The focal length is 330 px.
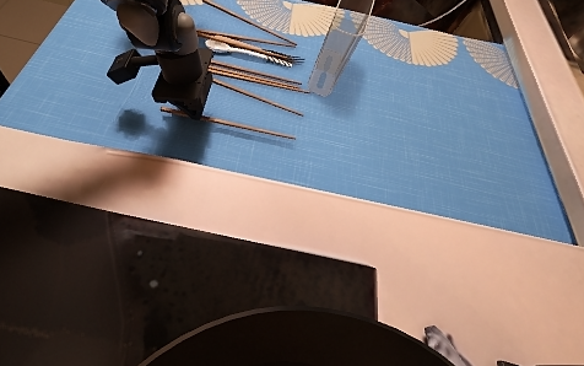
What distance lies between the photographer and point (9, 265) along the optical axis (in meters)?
0.337

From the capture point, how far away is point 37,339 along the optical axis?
319 mm

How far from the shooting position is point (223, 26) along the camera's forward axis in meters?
0.667

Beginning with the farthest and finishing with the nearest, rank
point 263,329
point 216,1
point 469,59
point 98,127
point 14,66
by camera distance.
point 14,66, point 469,59, point 216,1, point 98,127, point 263,329

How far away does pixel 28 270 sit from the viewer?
341 mm

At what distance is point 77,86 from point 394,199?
1.869 feet

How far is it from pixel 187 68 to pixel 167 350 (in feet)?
1.085

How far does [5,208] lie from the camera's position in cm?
36.0

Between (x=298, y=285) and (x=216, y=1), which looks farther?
(x=216, y=1)

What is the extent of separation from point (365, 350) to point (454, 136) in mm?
530

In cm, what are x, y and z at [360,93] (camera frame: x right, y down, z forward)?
(13.2, -18.0, 67.3)

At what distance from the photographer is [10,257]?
1.119 feet

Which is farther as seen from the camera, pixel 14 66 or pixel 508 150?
pixel 14 66

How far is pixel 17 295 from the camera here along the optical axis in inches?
12.95

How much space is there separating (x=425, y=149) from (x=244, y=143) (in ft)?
1.109

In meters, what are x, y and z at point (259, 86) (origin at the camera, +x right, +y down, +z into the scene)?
(-0.064, -0.185, 0.617)

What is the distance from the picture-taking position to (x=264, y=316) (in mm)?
242
